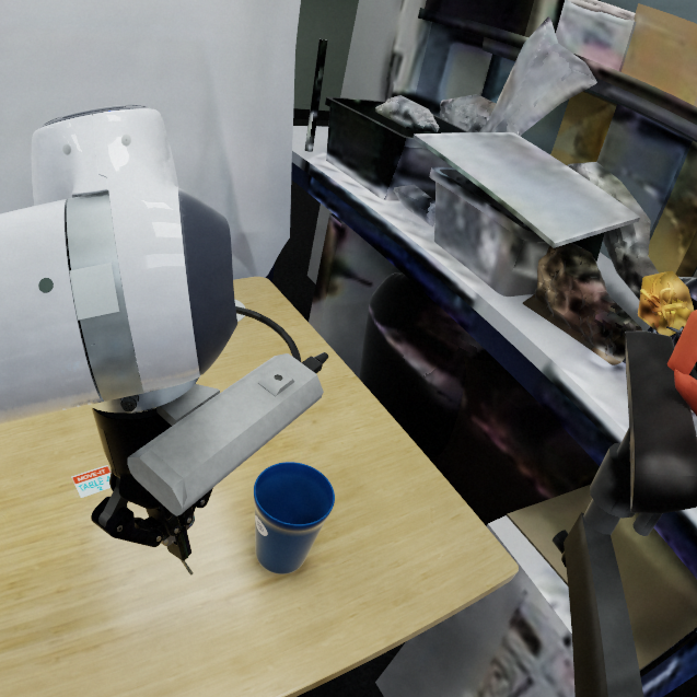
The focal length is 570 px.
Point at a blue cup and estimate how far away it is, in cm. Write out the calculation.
Position in the image: (280, 491)
Opposite edges: (255, 518), (327, 518)
Span in pixels = 327 - 255 = 72 px
True span ≈ 7.6 cm
Distance = focal length * true span / span in pixels = 570 * 7.6 / 72 = 60.2 cm
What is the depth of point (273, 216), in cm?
144.5
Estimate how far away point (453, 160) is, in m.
0.965
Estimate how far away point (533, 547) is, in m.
0.781
